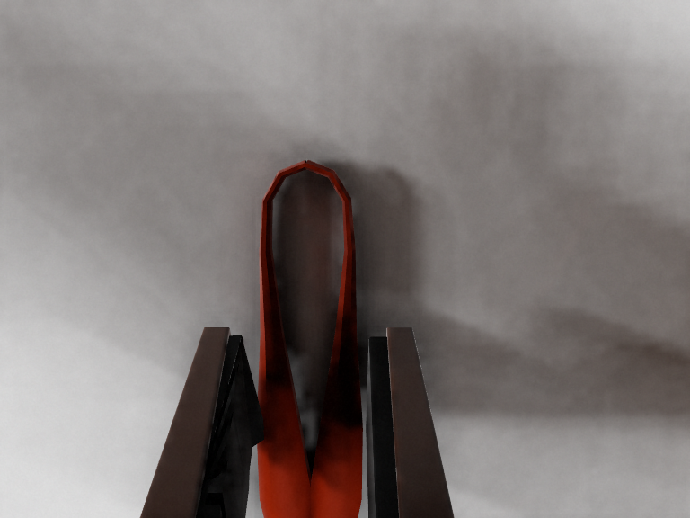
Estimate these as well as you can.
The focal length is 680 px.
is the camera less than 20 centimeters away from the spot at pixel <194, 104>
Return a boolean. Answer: true
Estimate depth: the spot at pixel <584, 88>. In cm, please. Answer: 12.4 centimeters
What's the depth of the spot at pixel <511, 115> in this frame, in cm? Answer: 12.5 centimeters
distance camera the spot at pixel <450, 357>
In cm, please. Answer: 13.2 centimeters
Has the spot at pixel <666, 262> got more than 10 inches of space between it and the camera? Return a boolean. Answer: false
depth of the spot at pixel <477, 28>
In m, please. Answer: 0.122 meters
